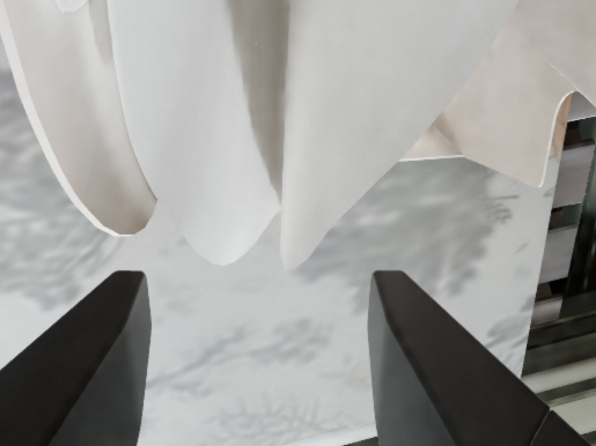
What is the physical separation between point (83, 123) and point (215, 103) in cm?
4.0

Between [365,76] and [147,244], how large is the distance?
0.118m

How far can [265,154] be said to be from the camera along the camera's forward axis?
0.451 feet

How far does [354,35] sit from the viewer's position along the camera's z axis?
73mm

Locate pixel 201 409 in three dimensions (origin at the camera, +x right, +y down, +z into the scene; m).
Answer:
(-0.027, 0.052, 0.215)

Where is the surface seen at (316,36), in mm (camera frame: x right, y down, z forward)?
(2, -21, 87)

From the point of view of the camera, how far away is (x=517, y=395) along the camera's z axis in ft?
0.248

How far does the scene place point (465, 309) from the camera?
224 millimetres

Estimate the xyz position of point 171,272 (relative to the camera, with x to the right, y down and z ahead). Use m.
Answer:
(-0.030, 0.012, 0.186)

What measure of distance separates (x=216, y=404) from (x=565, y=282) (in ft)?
0.513

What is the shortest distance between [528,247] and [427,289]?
0.030 meters

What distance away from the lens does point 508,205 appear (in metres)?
0.206

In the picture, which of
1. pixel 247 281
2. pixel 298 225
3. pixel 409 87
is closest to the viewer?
pixel 409 87

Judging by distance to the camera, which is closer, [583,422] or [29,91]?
[29,91]

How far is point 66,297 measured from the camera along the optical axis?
18.1cm

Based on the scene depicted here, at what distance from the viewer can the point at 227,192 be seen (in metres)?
0.103

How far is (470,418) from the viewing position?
0.072 meters

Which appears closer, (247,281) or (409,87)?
(409,87)

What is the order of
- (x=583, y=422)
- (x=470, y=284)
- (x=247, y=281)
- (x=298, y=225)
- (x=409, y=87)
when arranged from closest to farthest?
(x=409, y=87)
(x=298, y=225)
(x=247, y=281)
(x=470, y=284)
(x=583, y=422)

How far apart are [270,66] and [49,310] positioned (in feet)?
0.284

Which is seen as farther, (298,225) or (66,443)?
(298,225)

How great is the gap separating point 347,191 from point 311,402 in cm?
16.6

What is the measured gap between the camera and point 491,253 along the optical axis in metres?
0.214
